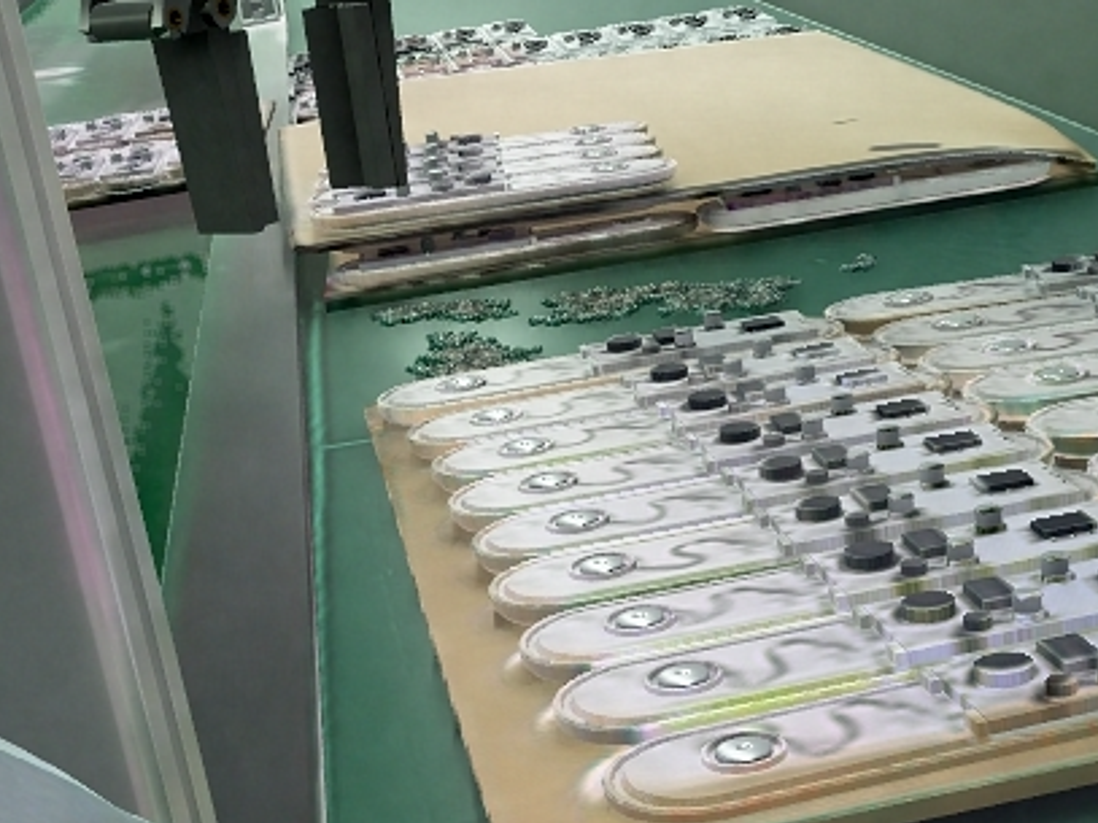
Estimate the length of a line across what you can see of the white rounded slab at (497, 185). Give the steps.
Real span ≈ 14.3 cm
Endpoints: (310, 212), (674, 160)
Apparent span = sqrt((674 - 310)^2 + (212 - 160)^2) = 368 px
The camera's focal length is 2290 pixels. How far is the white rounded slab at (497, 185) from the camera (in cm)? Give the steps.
Distance = focal length * real span / apparent span = 2290 * 14.3 / 368 = 89.0 cm
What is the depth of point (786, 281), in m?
0.82
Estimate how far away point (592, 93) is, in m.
1.18
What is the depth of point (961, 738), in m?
0.41
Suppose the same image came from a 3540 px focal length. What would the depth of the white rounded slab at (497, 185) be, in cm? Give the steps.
Distance = focal length * real span / apparent span = 3540 * 14.3 / 368 = 137.6 cm
